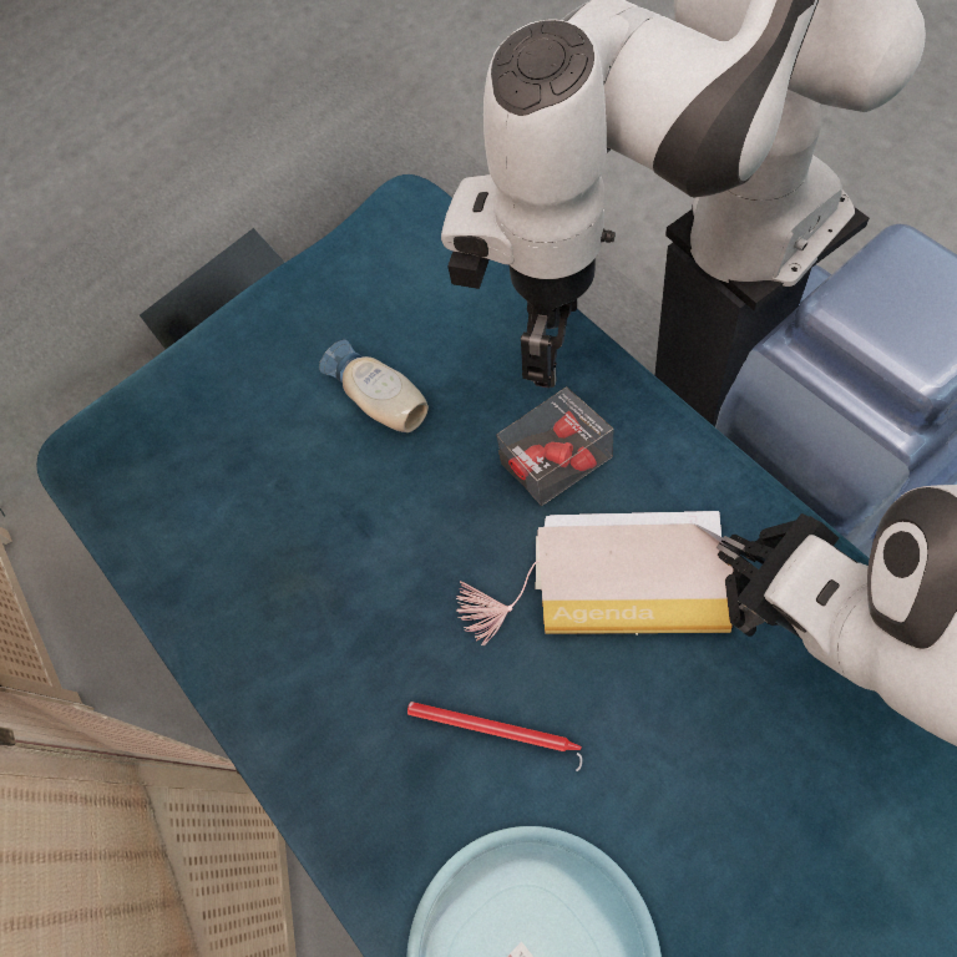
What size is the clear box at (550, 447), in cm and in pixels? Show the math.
True size ~ 11.1 cm
Edges: (520, 468), (598, 415)
Size in the image = sqrt((598 - 520)**2 + (468 - 415)**2) = 94 px
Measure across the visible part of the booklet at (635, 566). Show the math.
True size ~ 14.8 cm
Edges: (634, 513), (637, 635)
Size in the image = sqrt((637 - 634)**2 + (635 - 513)**2) = 122 px
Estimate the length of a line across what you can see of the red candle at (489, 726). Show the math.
True size ~ 19.4 cm
Edges: (407, 707), (580, 748)
Size in the image = sqrt((580 - 407)**2 + (748 - 707)**2) = 178 px
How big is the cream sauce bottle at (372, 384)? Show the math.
True size ~ 15.8 cm
Edges: (328, 349), (421, 423)
Size in the image = sqrt((421 - 328)**2 + (423 - 349)**2) = 119 px
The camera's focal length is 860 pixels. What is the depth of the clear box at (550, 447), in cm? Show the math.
Distance = focal length * true size / size in the image = 860 * 11.1 / 94 = 101.6 cm
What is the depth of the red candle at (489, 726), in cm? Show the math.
Distance = focal length * true size / size in the image = 860 * 19.4 / 178 = 93.7 cm
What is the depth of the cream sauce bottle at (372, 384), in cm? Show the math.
Distance = focal length * true size / size in the image = 860 * 15.8 / 119 = 114.2 cm
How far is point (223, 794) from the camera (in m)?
1.418
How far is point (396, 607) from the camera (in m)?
1.027
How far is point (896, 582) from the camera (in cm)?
59.9
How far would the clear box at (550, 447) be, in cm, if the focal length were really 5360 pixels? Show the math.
Distance = focal length * true size / size in the image = 5360 * 11.1 / 94 = 632.9 cm
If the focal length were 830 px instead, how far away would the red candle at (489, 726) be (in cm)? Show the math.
Distance = focal length * true size / size in the image = 830 * 19.4 / 178 = 90.5 cm
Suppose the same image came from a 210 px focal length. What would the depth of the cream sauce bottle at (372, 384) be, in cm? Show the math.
Distance = focal length * true size / size in the image = 210 * 15.8 / 119 = 27.9 cm
